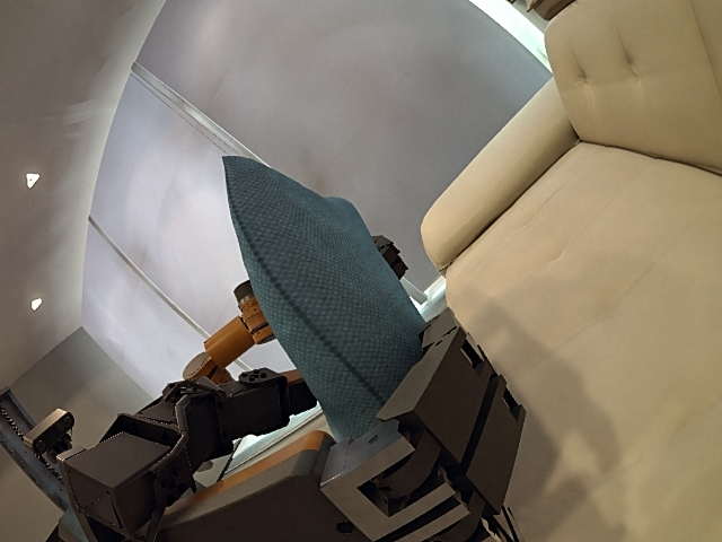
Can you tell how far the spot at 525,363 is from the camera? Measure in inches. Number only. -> 15.8
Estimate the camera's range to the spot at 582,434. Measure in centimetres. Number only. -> 24.0
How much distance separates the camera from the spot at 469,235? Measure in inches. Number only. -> 36.5
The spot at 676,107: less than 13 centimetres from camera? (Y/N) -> N
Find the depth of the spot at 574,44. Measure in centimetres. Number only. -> 46.2
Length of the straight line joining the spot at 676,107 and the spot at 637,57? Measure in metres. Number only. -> 0.106
